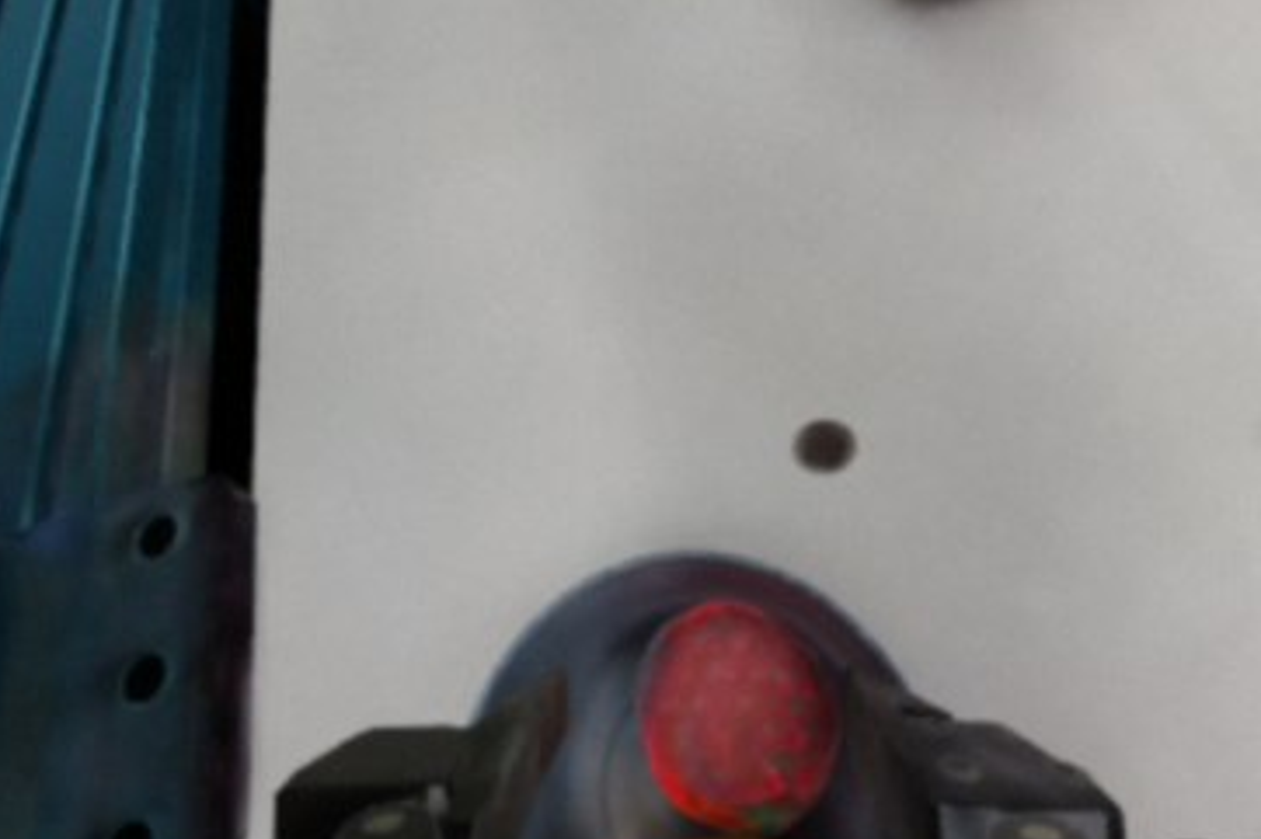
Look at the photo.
How far should the jaws open to grab the red fruit located at (771,704)? In cm, please. Number only.
5.3

